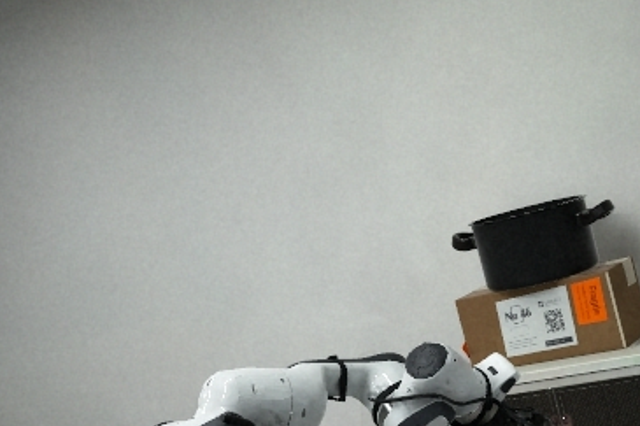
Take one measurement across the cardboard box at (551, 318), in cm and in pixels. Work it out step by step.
Real span ≈ 14.9 cm
Edges: (544, 284), (560, 359)
Span in pixels = √((560 − 544)² + (359 − 284)²) = 77 px
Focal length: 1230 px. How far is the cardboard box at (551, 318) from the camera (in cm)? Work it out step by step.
Distance from the camera = focal length × real span / span in pixels = 1230 × 14.9 / 77 = 238.0 cm
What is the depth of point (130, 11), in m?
3.068
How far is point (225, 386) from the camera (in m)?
1.738
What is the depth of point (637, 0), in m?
2.442
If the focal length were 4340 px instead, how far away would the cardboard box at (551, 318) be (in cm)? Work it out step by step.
Distance from the camera = focal length × real span / span in pixels = 4340 × 14.9 / 77 = 839.8 cm
